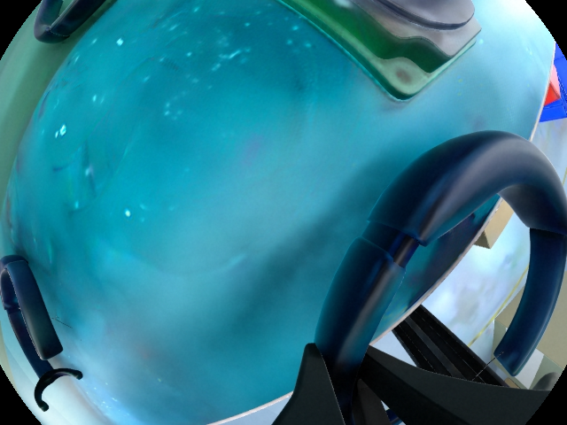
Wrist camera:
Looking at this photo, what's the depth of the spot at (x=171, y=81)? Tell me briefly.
The spot at (x=171, y=81) is at a depth of 4.1 in.
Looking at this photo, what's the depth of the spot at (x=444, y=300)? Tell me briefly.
The spot at (x=444, y=300) is at a depth of 35.9 in.
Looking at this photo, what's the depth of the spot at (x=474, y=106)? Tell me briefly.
The spot at (x=474, y=106) is at a depth of 4.1 in.
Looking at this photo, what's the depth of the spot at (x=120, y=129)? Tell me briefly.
The spot at (x=120, y=129) is at a depth of 4.2 in.
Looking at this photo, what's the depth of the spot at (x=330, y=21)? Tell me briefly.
The spot at (x=330, y=21) is at a depth of 3.6 in.
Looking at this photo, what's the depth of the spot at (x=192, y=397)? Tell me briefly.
The spot at (x=192, y=397) is at a depth of 5.1 in.
